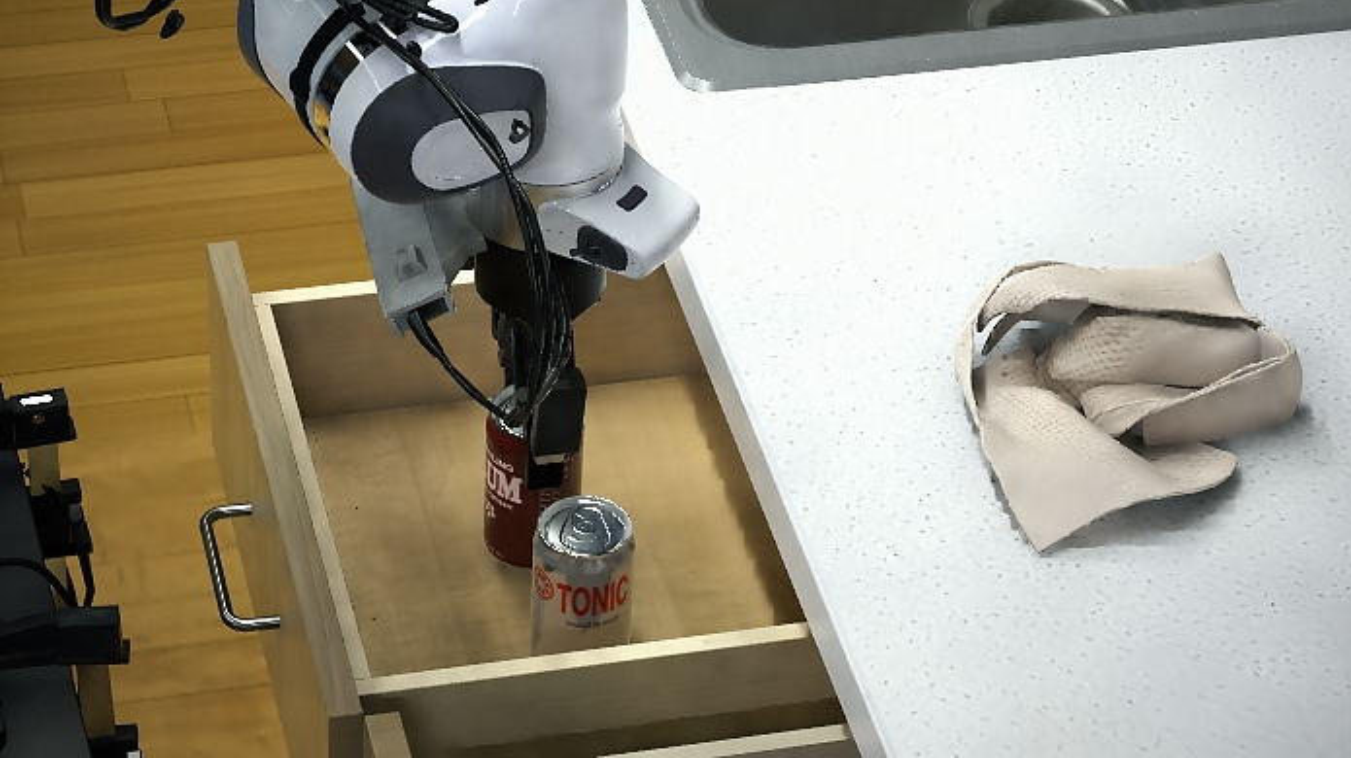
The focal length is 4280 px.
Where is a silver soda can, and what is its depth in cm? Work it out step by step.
Position in the image: (578, 547)
Endpoints: (532, 575), (633, 578)
Apparent size = √((633 − 532)² + (578 − 575)²) = 101 px
Actual size ≈ 5.7 cm
Depth = focal length × actual size / apparent size = 4280 × 5.7 / 101 = 241.5 cm
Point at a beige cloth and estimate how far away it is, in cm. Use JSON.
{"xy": [1095, 358], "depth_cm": 240.5}
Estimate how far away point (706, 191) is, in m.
2.592
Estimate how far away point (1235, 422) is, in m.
2.419
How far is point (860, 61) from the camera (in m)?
2.703
